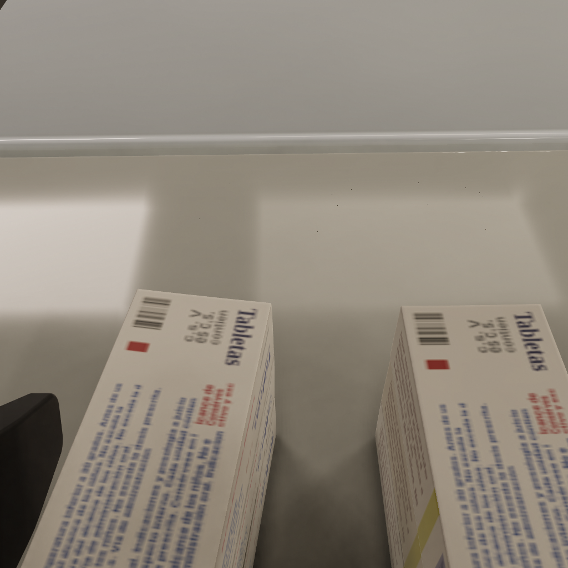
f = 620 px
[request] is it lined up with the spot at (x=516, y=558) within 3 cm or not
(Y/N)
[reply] N
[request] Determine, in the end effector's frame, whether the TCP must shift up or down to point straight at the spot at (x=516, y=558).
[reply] down
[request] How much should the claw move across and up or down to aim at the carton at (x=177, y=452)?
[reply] 3.3 cm left; 3.4 cm down
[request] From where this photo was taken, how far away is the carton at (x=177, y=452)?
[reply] about 15.6 cm
